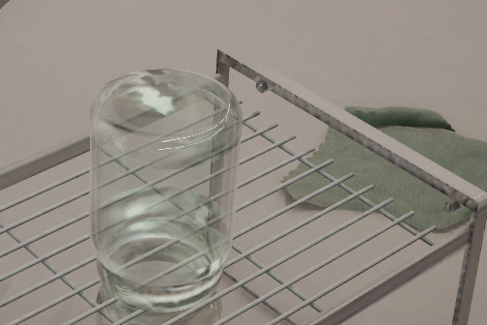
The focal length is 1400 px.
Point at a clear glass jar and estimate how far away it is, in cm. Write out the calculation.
Location: (137, 245)
Edge pixels: (164, 312), (166, 68)
Size in pixels = √((166 − 164)² + (312 − 68)²) = 244 px
Actual size ≈ 12.8 cm
Distance = focal length × actual size / size in pixels = 1400 × 12.8 / 244 = 73.4 cm
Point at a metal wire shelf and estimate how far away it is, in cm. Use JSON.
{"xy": [412, 164], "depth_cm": 82.8}
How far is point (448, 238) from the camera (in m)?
0.80
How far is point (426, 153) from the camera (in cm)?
112.8
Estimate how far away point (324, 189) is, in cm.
84.5
